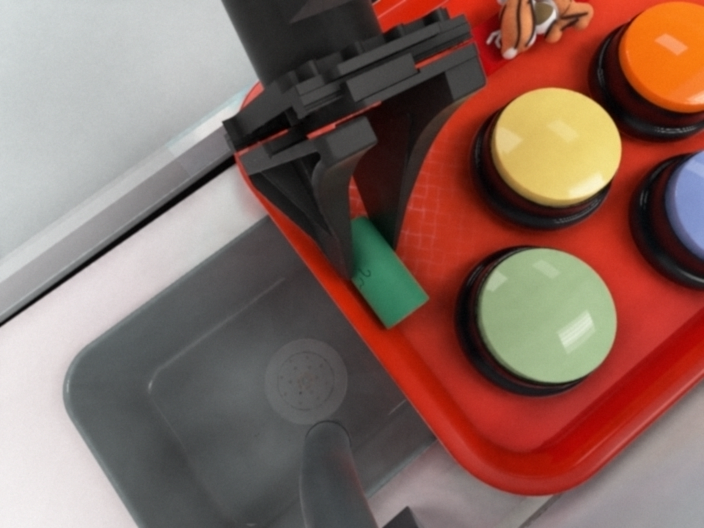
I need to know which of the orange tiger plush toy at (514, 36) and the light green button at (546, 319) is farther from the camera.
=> orange tiger plush toy
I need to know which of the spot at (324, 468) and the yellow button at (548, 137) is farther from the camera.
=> yellow button at (548, 137)
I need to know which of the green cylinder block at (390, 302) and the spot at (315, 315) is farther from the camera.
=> spot at (315, 315)
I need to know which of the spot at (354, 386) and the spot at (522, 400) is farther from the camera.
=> spot at (354, 386)
